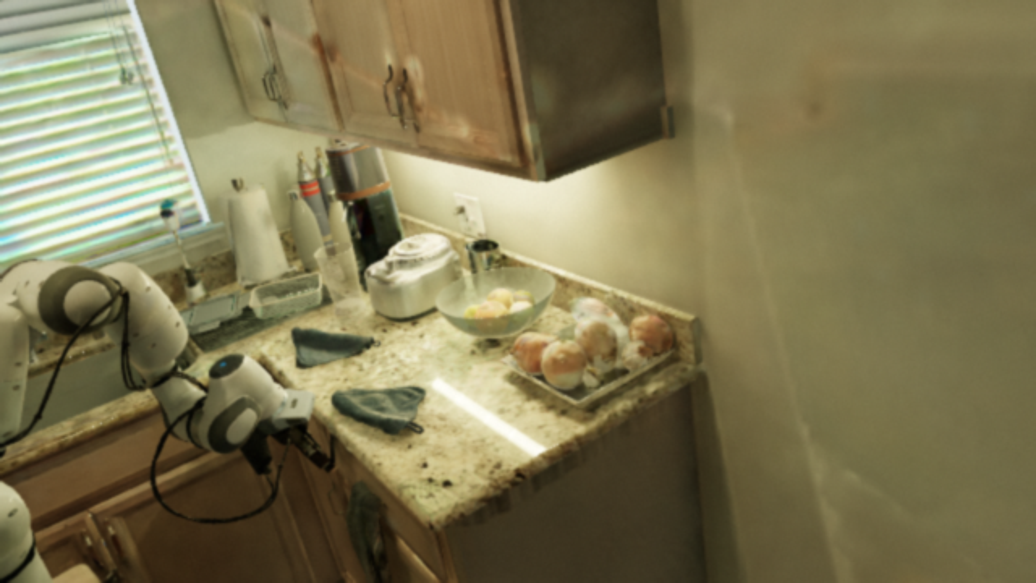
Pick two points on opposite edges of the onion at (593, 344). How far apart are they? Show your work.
Real span ≈ 8.1 cm
Edges: (578, 344), (617, 344)
Span in the image = 617 - 578 = 39 px
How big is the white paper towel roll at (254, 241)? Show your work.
Real span ≈ 28.8 cm
Edges: (242, 191), (264, 279)
Span in the image = sqrt((264 - 242)^2 + (279 - 191)^2) = 91 px
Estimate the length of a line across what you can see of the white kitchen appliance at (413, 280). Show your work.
Real span ≈ 26.1 cm
Edges: (375, 312), (451, 249)
Span in the image = sqrt((451 - 375)^2 + (312 - 249)^2) = 99 px
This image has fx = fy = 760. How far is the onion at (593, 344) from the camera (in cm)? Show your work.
Depth = focal length * real span / span in the image = 760 * 8.1 / 39 = 157.8 cm
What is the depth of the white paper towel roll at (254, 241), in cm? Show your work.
Depth = focal length * real span / span in the image = 760 * 28.8 / 91 = 240.5 cm
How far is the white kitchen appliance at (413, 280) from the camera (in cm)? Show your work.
Depth = focal length * real span / span in the image = 760 * 26.1 / 99 = 200.4 cm
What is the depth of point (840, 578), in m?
1.49
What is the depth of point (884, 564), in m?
1.38
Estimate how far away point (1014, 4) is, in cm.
89.3
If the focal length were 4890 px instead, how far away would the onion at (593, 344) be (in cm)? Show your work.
Depth = focal length * real span / span in the image = 4890 * 8.1 / 39 = 1015.6 cm
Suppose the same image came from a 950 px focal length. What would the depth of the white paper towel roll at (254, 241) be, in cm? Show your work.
Depth = focal length * real span / span in the image = 950 * 28.8 / 91 = 300.7 cm
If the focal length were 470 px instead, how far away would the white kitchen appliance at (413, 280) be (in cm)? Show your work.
Depth = focal length * real span / span in the image = 470 * 26.1 / 99 = 123.9 cm
